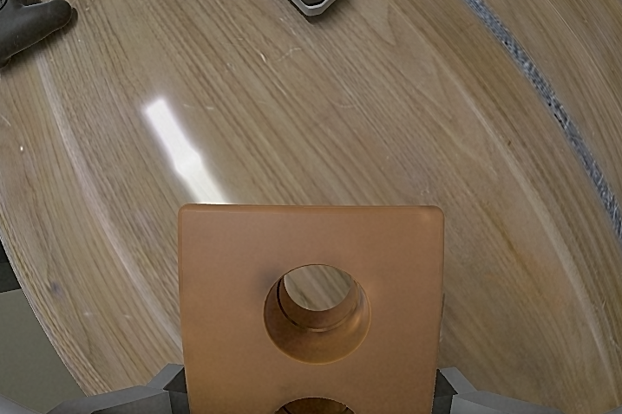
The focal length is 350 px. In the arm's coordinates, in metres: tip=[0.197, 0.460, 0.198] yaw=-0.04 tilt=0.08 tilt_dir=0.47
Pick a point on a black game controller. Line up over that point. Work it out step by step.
Black game controller: at (1, 9)
Where the gripper would land: (300, 292)
Error right in the picture ~ -0.274 m
Error up in the picture ~ 0.218 m
Picture right, in the arm's axes = (cos(yaw), sin(yaw)) = (cos(-0.04), sin(-0.04)) = (0.999, -0.040)
Picture up, in the arm's axes = (-sin(yaw), cos(yaw)) = (0.040, 0.999)
Move = error right * picture right + error up * picture up = -0.274 * (0.999, -0.040) + 0.218 * (0.040, 0.999) = (-0.265, 0.229) m
Goal = tip + move = (0.197, 0.460) + (-0.265, 0.229) = (-0.068, 0.689) m
Distance to move = sqrt((-0.265)**2 + 0.229**2) = 0.350 m
Lined up to begin with (within 0.02 m)? 0.350 >= 0.02, so no
